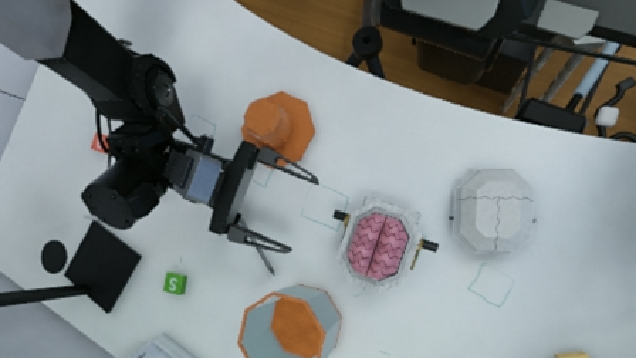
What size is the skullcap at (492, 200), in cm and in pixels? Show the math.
Actual span ~ 9.5 cm
Edges: (492, 169), (492, 253)
Apparent span = 253 - 169 = 84 px
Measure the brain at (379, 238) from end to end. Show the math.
Actual span ~ 7.0 cm
Edges: (367, 276), (387, 216)
Apparent span = sqrt((387 - 367)**2 + (276 - 216)**2) = 63 px
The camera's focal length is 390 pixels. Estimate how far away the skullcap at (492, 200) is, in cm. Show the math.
Distance = focal length * actual span / apparent span = 390 * 9.5 / 84 = 44.1 cm
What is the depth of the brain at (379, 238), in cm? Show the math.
Distance = focal length * actual span / apparent span = 390 * 7.0 / 63 = 43.3 cm
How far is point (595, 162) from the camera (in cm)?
44.1
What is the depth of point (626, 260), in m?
0.428
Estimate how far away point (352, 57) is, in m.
0.819
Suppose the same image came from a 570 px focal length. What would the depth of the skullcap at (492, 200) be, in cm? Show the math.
Distance = focal length * actual span / apparent span = 570 * 9.5 / 84 = 64.5 cm
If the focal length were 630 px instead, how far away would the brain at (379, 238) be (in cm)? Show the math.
Distance = focal length * actual span / apparent span = 630 * 7.0 / 63 = 70.0 cm
